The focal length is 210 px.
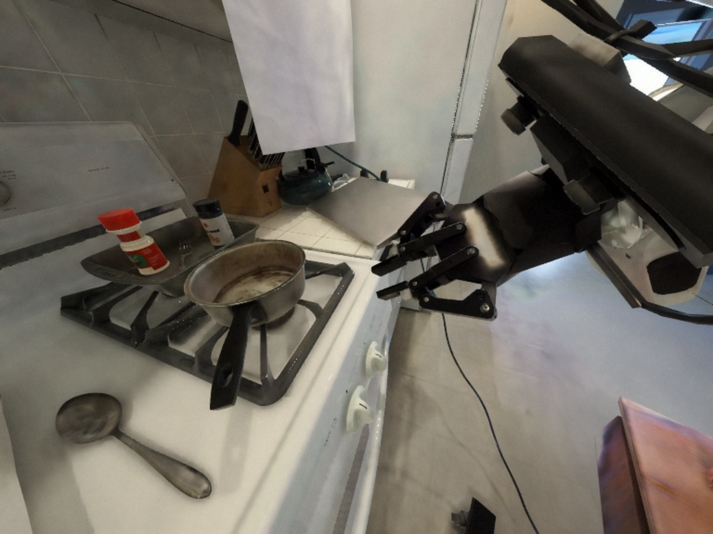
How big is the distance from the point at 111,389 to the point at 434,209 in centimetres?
42.7

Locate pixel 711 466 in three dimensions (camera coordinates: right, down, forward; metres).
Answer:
(0.384, 0.216, 0.224)

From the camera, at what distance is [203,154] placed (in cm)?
67.5

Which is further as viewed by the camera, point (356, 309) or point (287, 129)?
point (287, 129)

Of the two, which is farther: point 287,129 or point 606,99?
point 287,129

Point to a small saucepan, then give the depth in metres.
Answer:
[237,292], 0.339 metres

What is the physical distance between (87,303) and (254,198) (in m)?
0.41

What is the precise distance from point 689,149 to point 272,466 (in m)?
0.30

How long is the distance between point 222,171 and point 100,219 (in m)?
0.35

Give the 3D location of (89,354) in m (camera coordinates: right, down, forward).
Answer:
(-0.374, 0.123, 0.290)

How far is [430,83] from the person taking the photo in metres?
0.83

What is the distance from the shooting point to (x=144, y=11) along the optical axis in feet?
1.63

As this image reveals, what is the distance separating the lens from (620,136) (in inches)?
3.05

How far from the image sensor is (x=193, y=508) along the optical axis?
16.7 centimetres

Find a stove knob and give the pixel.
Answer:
[373, 358]

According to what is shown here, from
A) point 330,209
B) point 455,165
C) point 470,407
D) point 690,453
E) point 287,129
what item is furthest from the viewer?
point 470,407

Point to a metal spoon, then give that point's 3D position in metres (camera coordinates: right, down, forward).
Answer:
(74, 415), at (-0.294, 0.155, 0.216)

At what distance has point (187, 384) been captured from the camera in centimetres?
25.0

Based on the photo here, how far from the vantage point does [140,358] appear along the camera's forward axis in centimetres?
28.2

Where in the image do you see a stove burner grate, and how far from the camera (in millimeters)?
[251,391], 229 millimeters

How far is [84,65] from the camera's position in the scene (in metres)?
0.43
